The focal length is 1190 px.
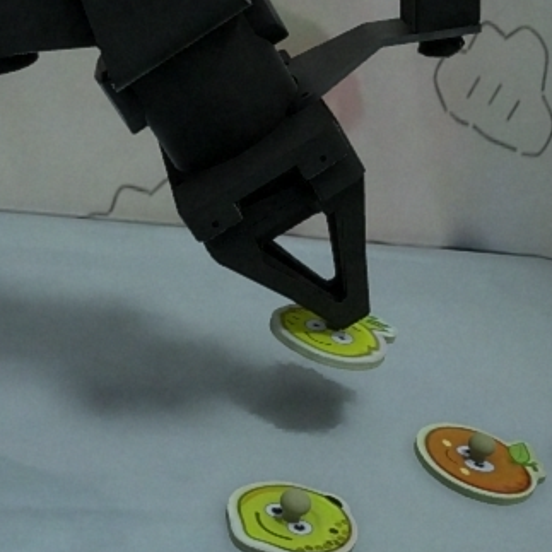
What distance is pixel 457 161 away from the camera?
2.456 ft

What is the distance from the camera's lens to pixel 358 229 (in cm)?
48.1

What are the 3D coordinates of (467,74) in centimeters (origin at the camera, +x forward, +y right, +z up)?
(70.9, 11.0, 11.6)

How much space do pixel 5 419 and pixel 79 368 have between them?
5.9cm

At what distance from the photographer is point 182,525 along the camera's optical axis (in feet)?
1.402

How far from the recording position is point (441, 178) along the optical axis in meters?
0.754

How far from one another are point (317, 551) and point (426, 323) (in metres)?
0.251

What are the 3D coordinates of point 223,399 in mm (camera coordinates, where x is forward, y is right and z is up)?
(523, -23, -54)

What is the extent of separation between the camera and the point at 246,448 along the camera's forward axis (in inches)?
19.25

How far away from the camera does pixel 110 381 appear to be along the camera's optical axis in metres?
0.512

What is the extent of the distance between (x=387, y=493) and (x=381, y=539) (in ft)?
0.113

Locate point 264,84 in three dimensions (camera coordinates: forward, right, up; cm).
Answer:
(44.5, -0.5, 7.0)

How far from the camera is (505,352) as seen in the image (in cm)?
64.7

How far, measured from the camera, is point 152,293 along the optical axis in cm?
60.8

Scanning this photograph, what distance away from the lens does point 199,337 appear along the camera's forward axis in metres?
0.573
